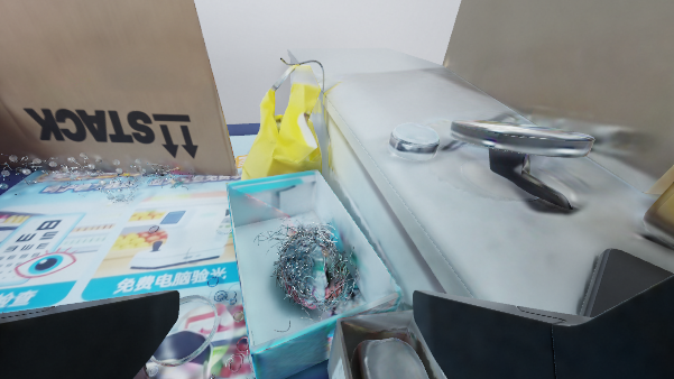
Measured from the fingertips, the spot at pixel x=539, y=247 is 21.2 cm away.
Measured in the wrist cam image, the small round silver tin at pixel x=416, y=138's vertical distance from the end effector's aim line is 12.1 cm up.
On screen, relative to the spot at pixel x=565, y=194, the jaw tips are lower.
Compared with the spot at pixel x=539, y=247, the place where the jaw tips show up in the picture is lower.
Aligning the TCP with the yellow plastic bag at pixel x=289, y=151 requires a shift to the left.
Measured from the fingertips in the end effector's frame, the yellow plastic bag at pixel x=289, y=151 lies 4.0 cm left, 14.7 cm up and 36.0 cm forward.
